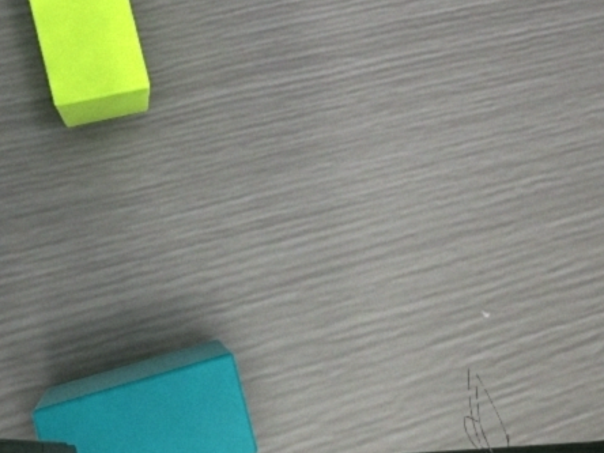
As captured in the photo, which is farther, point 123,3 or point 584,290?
point 584,290

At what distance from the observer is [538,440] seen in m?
0.20

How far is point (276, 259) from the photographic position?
181 millimetres

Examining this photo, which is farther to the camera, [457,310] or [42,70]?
[457,310]

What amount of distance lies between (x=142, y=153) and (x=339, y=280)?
72 mm

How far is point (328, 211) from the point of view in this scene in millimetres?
186

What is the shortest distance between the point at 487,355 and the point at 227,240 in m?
0.09

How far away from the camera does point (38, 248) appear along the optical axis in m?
0.16

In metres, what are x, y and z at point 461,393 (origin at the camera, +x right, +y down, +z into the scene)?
(0.049, 0.052, 0.196)

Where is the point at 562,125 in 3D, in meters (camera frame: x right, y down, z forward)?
(0.086, -0.034, 0.210)

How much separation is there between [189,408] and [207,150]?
7.5 centimetres

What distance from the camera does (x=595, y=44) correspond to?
0.21 meters

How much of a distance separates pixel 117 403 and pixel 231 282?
5.0 cm

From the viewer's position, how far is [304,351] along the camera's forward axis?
0.598 feet

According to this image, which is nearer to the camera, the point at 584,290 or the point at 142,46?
the point at 142,46

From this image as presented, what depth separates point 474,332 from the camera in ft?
0.65

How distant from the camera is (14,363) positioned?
15.9 cm
